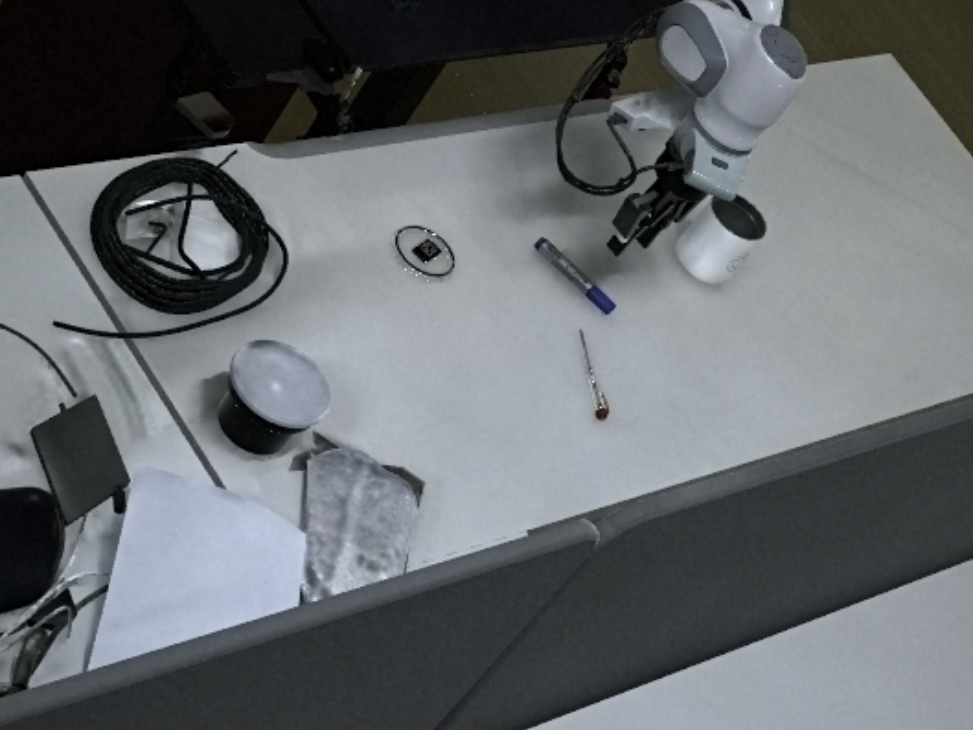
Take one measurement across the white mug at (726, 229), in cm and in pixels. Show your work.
Real size ≈ 12.6 cm
Endpoints: (689, 275), (750, 201)
Size in the image = √((750 - 689)² + (275 - 201)²) = 96 px
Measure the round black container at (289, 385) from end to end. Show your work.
Real size ≈ 12.3 cm
Endpoints: (261, 455), (290, 345)
Size in the image = √((290 - 261)² + (455 - 345)²) = 114 px
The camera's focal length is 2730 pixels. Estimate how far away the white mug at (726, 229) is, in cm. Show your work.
Distance = focal length · real size / size in the image = 2730 · 12.6 / 96 = 358.3 cm
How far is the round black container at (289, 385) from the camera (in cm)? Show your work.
Distance = focal length · real size / size in the image = 2730 · 12.3 / 114 = 294.6 cm
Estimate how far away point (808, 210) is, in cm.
379.1
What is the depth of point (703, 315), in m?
3.51
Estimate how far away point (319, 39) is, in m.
3.31
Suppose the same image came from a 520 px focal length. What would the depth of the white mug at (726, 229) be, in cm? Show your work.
Distance = focal length · real size / size in the image = 520 · 12.6 / 96 = 68.2 cm
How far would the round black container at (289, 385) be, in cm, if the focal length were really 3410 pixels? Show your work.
Distance = focal length · real size / size in the image = 3410 · 12.3 / 114 = 367.9 cm
